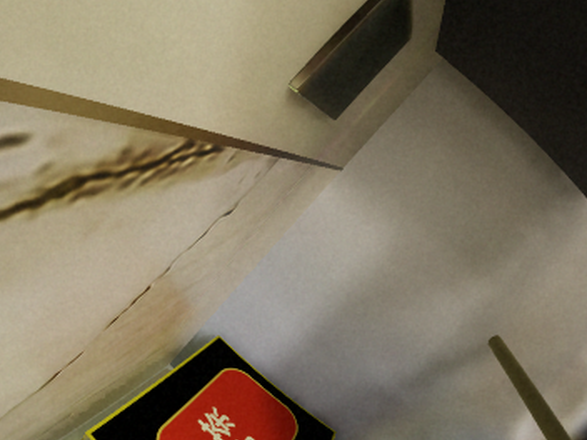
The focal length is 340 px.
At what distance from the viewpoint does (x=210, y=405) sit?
1.438ft

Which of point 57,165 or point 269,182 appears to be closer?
point 57,165

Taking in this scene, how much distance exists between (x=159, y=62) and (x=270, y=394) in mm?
557

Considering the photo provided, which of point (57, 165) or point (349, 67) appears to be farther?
point (349, 67)

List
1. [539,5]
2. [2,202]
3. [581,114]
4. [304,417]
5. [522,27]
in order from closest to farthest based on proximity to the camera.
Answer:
[2,202] → [539,5] → [522,27] → [581,114] → [304,417]

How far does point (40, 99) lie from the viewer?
69mm

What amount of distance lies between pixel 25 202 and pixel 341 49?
158mm

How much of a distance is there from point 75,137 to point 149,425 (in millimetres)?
397

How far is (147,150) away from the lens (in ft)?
0.411

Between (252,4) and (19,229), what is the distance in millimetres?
114

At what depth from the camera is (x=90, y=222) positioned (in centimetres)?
12.8

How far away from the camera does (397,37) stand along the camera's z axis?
0.668 feet

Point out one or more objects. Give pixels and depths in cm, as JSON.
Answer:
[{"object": "black wall socket", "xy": [319, 87], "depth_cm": 18.1}]

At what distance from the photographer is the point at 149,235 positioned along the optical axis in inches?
7.12

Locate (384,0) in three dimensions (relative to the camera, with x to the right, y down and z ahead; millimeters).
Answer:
(45, -114, 147)

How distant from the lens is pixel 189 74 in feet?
0.359

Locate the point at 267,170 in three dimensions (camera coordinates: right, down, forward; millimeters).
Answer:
(-19, -36, 251)

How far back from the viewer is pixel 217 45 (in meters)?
0.108
